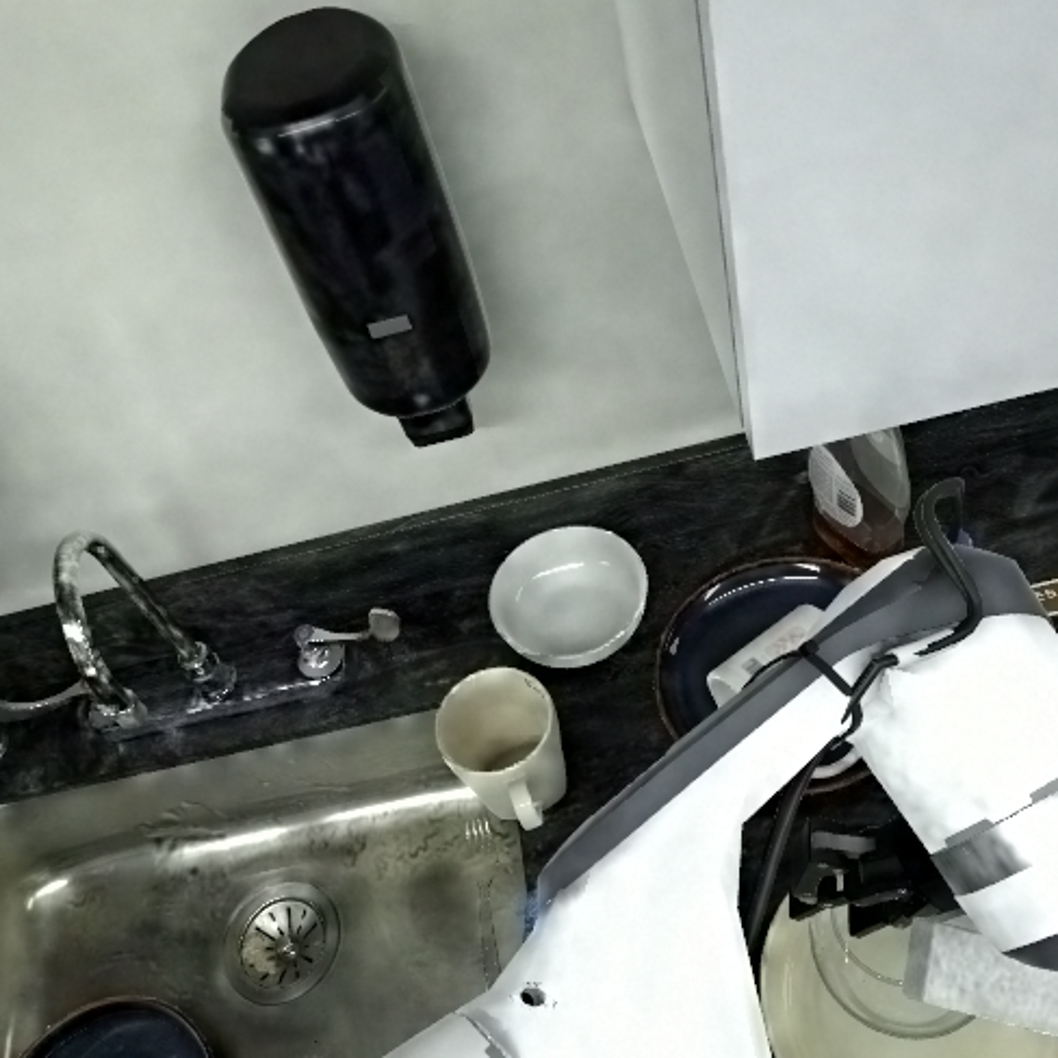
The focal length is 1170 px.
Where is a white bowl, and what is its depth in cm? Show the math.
Location: (560, 569)
Edges: (515, 650), (625, 539)
Size in the image = √((625 - 515)² + (650 - 539)²) = 156 px
Physical size ≈ 14.2 cm
Distance = focal length · physical size / size in the image = 1170 · 14.2 / 156 = 106.5 cm
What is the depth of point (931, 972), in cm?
54.9
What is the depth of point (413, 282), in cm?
71.1
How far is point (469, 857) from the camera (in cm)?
110.0
